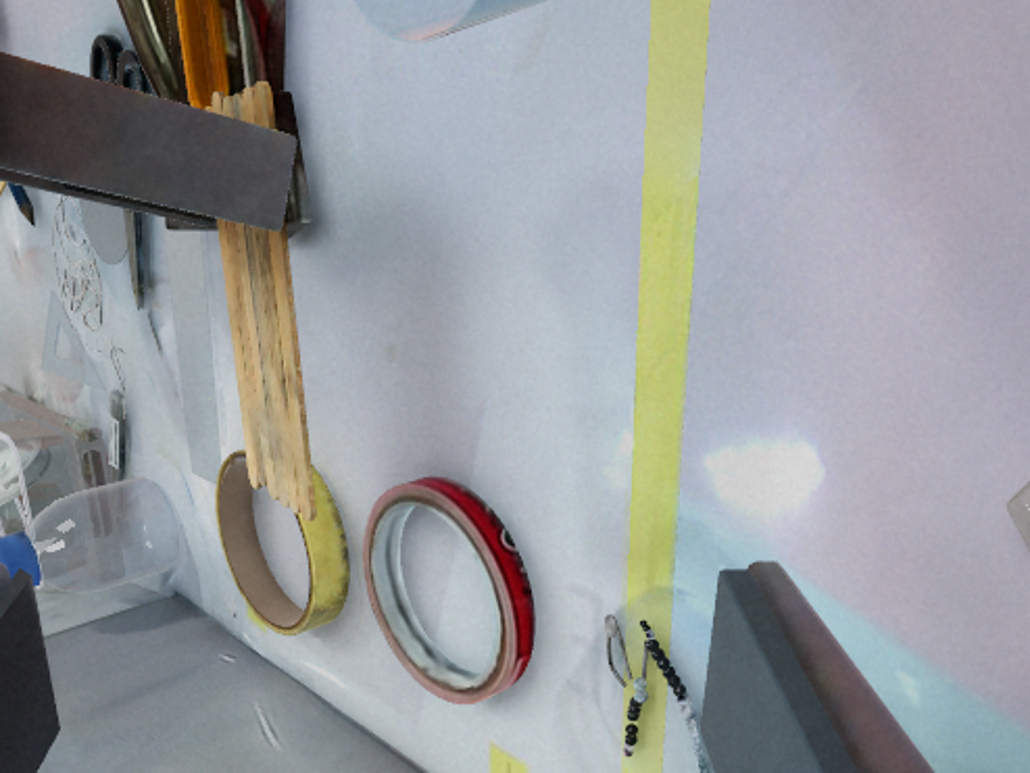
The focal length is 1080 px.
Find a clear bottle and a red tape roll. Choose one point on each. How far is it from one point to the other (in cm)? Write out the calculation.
Clear bottle: pixel (103, 540), depth ≈ 56.1 cm
Red tape roll: pixel (430, 661), depth ≈ 41.4 cm
Offset in the image plane ≈ 17.8 cm
Depth offset = 56.1 − 41.4 = 14.7 cm
Straight-line distance = √(offset in the image plane² + depth offset²) = √(17.8² + 14.7²) = 23.1 cm
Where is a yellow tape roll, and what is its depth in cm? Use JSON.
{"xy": [234, 484], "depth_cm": 49.8}
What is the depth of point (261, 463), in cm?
32.7
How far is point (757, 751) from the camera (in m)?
0.102
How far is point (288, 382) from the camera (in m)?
0.288
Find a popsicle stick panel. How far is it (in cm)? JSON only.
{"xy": [257, 319], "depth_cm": 30.2}
